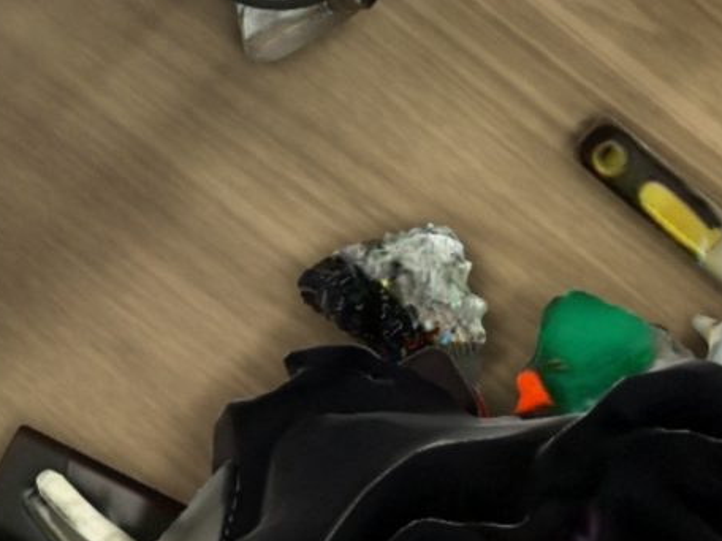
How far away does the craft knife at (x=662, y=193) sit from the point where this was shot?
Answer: Close to 1.70 metres.
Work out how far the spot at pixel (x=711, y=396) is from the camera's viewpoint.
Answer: Estimated at 1.56 metres.
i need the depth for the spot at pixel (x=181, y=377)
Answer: The camera is 1.70 metres from the spot at pixel (x=181, y=377).
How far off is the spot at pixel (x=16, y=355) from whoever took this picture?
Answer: Around 1.71 metres.
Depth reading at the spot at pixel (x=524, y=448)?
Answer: Depth: 1.55 metres.
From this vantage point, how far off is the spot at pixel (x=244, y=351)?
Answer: About 1.70 metres.
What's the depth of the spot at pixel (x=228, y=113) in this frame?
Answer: I'd say 1.74 metres.
